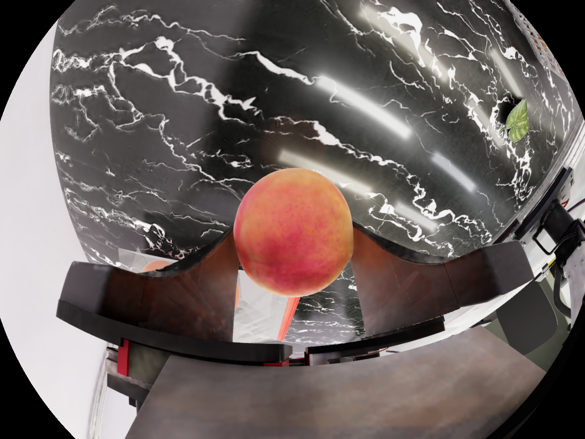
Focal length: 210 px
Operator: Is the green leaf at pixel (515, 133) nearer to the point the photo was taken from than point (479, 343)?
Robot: no
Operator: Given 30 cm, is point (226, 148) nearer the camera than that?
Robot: yes
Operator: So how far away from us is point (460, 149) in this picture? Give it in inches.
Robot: Relative to the camera, point (460, 149) sits at a depth of 7 in.
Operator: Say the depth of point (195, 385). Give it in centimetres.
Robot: In this image, the depth of point (195, 385) is roughly 2 cm.
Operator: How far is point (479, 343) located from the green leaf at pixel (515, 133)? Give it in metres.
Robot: The vector from point (479, 343) to the green leaf at pixel (515, 133) has a length of 0.28 m.
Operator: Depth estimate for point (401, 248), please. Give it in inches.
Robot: In this image, the depth of point (401, 248) is roughly 4 in.
